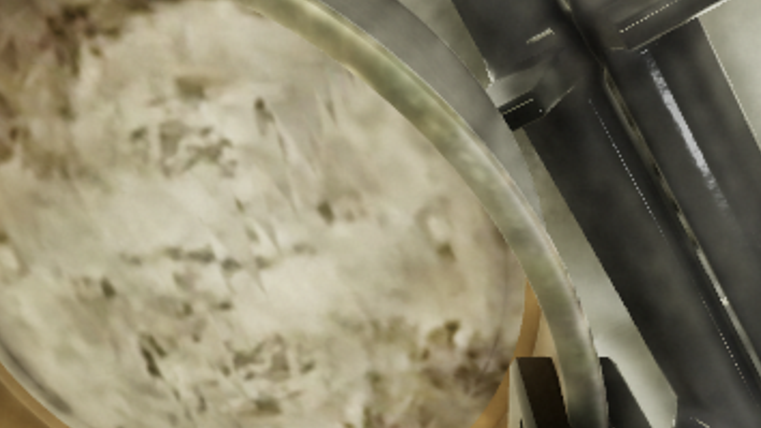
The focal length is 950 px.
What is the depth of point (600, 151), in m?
0.217
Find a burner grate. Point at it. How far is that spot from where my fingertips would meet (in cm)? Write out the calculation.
Where the fingertips would meet: pixel (559, 406), depth ≈ 17.1 cm
Burner grate: pixel (504, 22), depth ≈ 20.8 cm
Ahead = object depth − fingertip depth = 20.8 − 17.1 = 3.7 cm
Right of the fingertips ≈ -0.7 cm
Down from the fingertips ≈ -7.8 cm
Straight-line distance = √(ahead² + right² + down²) = √(3.7² + (-0.7)² + (-7.8)²) = 8.7 cm
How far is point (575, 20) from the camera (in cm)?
20.7
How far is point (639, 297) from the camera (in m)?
0.234
